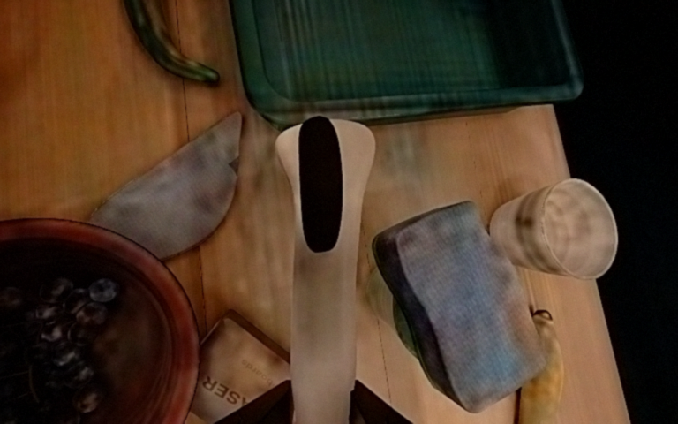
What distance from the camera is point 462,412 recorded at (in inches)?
11.49

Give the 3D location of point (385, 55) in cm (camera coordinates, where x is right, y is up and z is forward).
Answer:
(5.0, 17.1, 32.2)

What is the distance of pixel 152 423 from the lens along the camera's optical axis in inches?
6.58

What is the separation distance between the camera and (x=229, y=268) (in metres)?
0.25

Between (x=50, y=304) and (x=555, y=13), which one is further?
(x=555, y=13)

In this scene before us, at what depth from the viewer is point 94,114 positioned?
0.785 feet

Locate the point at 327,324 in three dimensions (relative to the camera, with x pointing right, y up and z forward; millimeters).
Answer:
(-4, -41, 107)

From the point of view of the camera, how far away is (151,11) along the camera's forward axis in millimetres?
238

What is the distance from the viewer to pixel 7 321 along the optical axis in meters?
0.20

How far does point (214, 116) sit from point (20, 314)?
7.59 inches

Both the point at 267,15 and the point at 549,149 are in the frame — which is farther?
the point at 549,149

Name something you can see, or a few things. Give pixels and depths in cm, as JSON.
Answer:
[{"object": "kitchen sponge", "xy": [463, 285], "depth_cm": 17.6}, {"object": "grapes", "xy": [44, 353], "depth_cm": 19.0}, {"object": "whitish round container", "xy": [551, 233], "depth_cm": 33.9}, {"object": "grey cloth", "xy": [186, 207], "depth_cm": 23.8}, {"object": "green toy chilli", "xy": [154, 38], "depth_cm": 23.9}]

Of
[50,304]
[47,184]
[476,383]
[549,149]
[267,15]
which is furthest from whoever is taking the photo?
[549,149]

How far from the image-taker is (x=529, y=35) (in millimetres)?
336

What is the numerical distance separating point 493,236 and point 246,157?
0.27 metres

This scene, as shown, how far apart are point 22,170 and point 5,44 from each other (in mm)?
101

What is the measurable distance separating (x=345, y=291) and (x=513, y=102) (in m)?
0.26

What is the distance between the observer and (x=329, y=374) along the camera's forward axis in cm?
10.5
